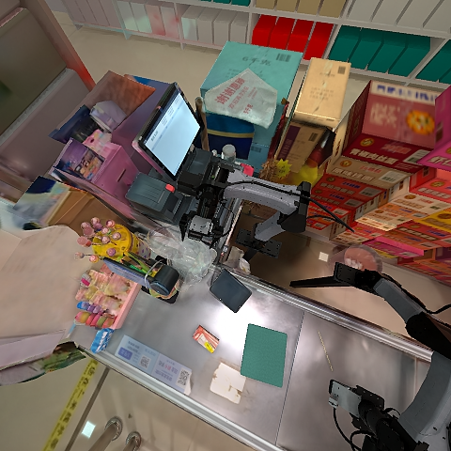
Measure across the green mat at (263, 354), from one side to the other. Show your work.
Real size ≈ 15.9 cm
Edges: (243, 351), (284, 358)
Size in the image = √((284 − 243)² + (358 − 351)²) = 42 px
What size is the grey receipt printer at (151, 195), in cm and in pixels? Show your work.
Real size ≈ 21.2 cm
Edges: (130, 186), (181, 208)
Size in the image = √((181 − 130)² + (208 − 186)²) = 56 px
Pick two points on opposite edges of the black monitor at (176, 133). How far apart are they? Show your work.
Real size ≈ 21.3 cm
Edges: (149, 116), (194, 145)
Size in the image = √((194 − 149)² + (145 − 116)²) = 54 px
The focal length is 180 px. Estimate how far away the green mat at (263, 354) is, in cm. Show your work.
Depth = focal length × real size ÷ size in the image = 180 × 15.9 ÷ 42 = 68.1 cm
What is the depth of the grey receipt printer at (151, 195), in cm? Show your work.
Depth = focal length × real size ÷ size in the image = 180 × 21.2 ÷ 56 = 68.1 cm
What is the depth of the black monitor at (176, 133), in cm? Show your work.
Depth = focal length × real size ÷ size in the image = 180 × 21.3 ÷ 54 = 71.0 cm
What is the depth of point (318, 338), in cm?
74.3
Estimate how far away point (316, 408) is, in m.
0.677
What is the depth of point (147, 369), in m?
0.728
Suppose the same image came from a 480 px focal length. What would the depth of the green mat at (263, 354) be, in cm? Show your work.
Depth = focal length × real size ÷ size in the image = 480 × 15.9 ÷ 42 = 181.7 cm
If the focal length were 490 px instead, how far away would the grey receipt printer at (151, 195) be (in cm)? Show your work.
Depth = focal length × real size ÷ size in the image = 490 × 21.2 ÷ 56 = 185.5 cm
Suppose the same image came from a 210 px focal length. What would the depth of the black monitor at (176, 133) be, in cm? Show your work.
Depth = focal length × real size ÷ size in the image = 210 × 21.3 ÷ 54 = 82.8 cm
